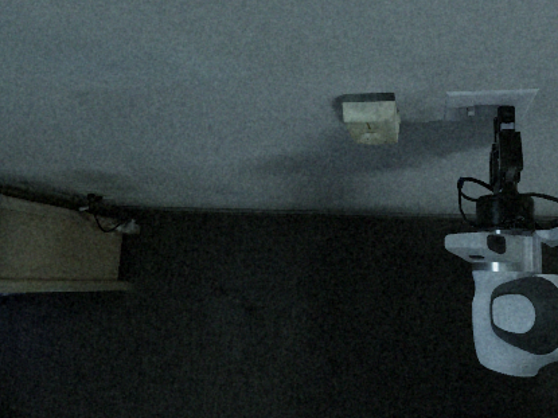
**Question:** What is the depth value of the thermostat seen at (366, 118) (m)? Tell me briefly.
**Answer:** From the lens, the thermostat seen at (366, 118) is about 0.68 m away.

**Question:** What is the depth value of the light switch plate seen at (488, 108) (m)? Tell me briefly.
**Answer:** From the lens, the light switch plate seen at (488, 108) is about 0.69 m away.

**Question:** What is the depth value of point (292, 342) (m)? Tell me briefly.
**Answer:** From the lens, point (292, 342) is about 1.95 m away.

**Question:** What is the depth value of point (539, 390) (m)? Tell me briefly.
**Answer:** From the lens, point (539, 390) is about 1.67 m away.

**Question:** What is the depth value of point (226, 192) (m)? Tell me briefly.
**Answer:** From the lens, point (226, 192) is about 1.61 m away.

